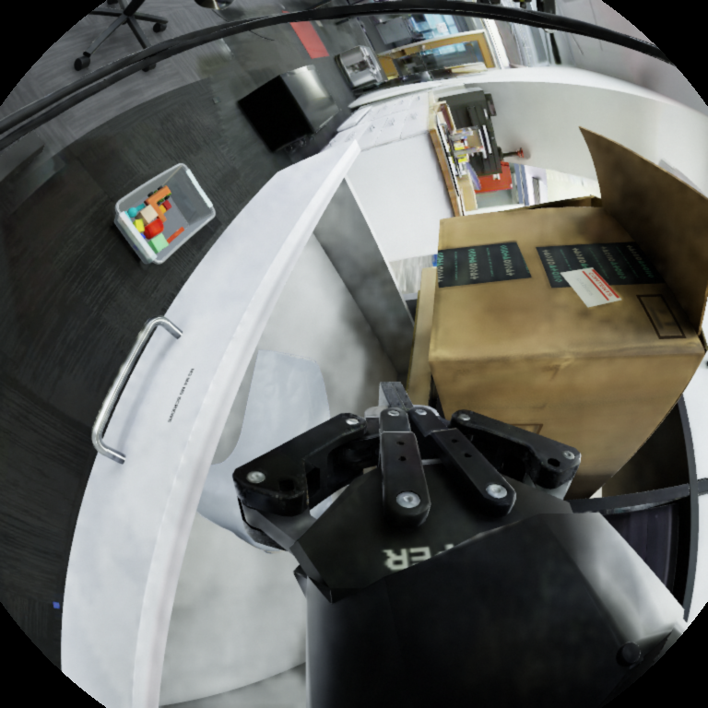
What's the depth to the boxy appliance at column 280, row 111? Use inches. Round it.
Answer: 44
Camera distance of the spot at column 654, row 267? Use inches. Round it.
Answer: 6
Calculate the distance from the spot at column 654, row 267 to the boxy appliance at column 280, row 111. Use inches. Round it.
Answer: 63
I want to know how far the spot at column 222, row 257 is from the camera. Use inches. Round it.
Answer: 10
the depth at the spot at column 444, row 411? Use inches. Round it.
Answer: 10
